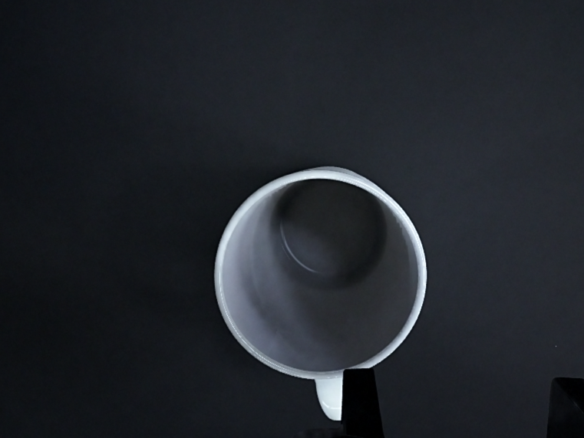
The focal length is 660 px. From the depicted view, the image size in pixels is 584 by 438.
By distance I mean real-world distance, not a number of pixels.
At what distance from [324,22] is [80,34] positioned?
0.137 m

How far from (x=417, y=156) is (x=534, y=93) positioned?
0.235ft

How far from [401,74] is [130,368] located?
23.8cm

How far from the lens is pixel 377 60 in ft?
1.196

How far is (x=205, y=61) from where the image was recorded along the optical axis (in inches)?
14.66

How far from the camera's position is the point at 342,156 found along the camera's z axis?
14.72 inches

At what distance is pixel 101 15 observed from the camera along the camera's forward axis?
0.373 m

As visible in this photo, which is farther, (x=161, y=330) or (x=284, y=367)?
(x=161, y=330)

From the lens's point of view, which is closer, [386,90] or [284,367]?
[284,367]

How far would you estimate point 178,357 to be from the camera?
0.400 metres

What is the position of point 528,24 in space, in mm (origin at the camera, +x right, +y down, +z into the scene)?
(128, -105, 355)

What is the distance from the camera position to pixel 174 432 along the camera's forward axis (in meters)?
0.408

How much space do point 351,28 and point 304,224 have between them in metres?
0.111

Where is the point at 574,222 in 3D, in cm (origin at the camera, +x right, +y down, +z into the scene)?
(16.1, 0.2, 36.9)

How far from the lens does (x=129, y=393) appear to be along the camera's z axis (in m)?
0.406

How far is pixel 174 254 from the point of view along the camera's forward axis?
0.391 meters

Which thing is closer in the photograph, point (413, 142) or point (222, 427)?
point (413, 142)
